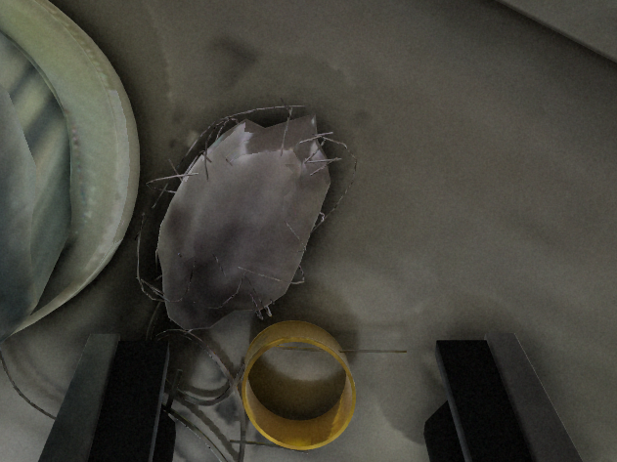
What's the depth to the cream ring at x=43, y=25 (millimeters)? 111 millimeters
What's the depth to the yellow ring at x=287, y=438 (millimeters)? 119 millimeters
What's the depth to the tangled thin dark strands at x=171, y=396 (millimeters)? 123 millimeters
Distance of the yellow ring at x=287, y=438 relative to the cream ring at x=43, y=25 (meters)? 0.075 meters
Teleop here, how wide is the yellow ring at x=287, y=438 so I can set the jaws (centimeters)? 1.8 centimeters
